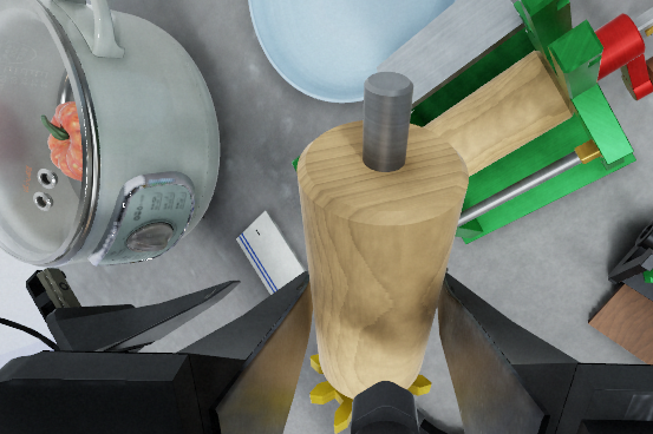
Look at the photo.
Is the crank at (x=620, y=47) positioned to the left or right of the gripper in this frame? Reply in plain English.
Relative to the end effector, the crank at (x=620, y=47) falls on the right.
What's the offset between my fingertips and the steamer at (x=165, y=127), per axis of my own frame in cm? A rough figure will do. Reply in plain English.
To bring the fingertips to the steamer at (x=165, y=127), the gripper must move 18 cm to the left, 1 cm up and 24 cm forward.
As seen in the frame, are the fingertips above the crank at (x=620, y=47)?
No.
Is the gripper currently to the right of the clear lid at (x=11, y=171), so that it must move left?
yes
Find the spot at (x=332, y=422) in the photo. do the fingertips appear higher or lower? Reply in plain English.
The fingertips are higher in the photo.
